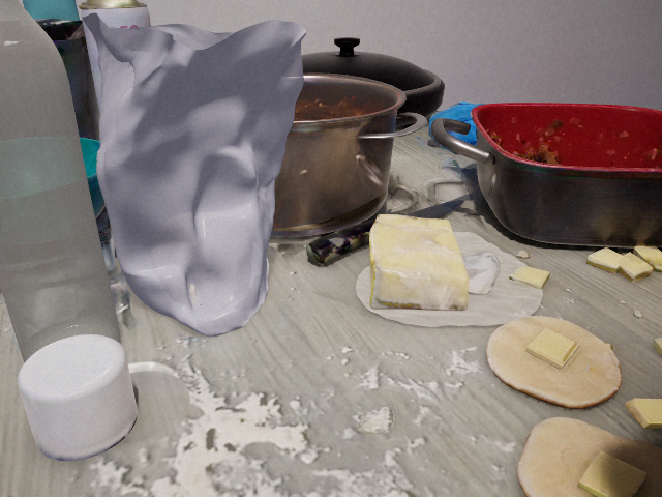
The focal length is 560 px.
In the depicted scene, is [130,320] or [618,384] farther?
[130,320]

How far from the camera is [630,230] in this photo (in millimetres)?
546

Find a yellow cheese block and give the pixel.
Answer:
[418,258]

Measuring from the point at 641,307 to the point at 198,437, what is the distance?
38.1cm

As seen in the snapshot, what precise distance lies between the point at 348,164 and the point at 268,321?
0.188 metres

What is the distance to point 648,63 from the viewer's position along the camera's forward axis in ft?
6.249

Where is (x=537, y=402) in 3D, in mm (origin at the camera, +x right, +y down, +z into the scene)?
(139, 104, 379)

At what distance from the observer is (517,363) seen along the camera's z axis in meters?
0.405

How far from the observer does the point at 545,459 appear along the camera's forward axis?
32.8 cm

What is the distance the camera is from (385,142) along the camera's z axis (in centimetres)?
58.9

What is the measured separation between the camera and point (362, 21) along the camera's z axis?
4.674ft

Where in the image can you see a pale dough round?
(596, 374)

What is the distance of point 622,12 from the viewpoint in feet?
5.784

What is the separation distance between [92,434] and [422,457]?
195 millimetres

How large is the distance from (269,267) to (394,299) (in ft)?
0.441

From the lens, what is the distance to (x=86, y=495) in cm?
31.1

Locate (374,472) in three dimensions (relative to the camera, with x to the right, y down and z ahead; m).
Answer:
(0.026, 0.130, 0.326)

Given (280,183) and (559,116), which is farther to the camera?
(559,116)

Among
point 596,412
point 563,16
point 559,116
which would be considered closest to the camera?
point 596,412

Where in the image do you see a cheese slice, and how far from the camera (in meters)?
(541, 348), 0.413 meters

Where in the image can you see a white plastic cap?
(63, 405)
